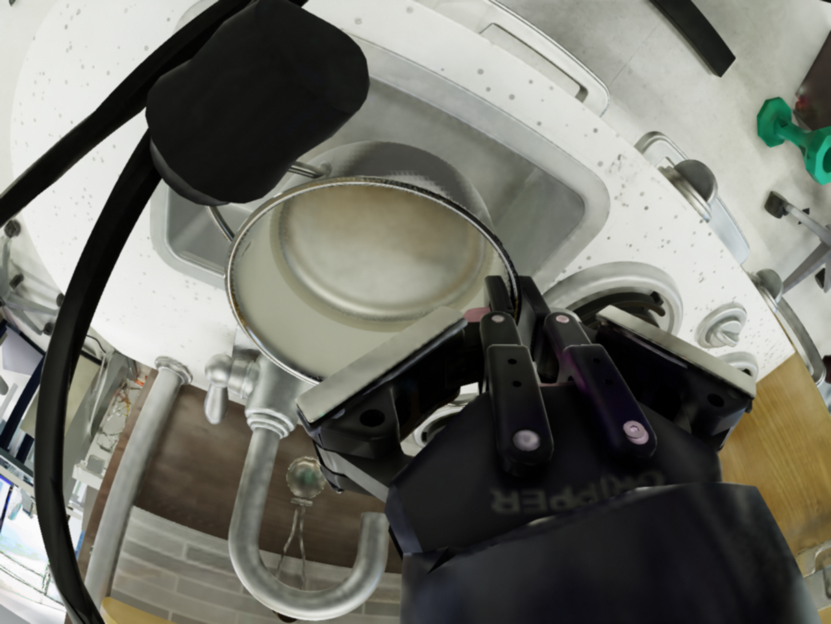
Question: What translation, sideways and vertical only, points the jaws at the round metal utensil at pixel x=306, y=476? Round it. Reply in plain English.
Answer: Jog 6 in to the left and 8 in down.

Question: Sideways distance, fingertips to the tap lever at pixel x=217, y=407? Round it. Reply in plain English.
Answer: It's 8 in to the left.

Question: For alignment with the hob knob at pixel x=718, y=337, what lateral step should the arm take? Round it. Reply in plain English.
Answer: Around 8 in to the right.

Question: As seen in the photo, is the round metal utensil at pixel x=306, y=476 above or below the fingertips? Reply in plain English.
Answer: The round metal utensil at pixel x=306, y=476 appears below the fingertips in the photo.

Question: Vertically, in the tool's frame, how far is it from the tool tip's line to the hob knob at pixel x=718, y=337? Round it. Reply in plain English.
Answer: Target offset 2 in down.

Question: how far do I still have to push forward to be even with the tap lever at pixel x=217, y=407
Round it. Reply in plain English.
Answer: 1 in forward.

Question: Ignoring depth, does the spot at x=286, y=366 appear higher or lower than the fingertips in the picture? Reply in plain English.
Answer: In the picture, the spot at x=286, y=366 appears lower than the fingertips.

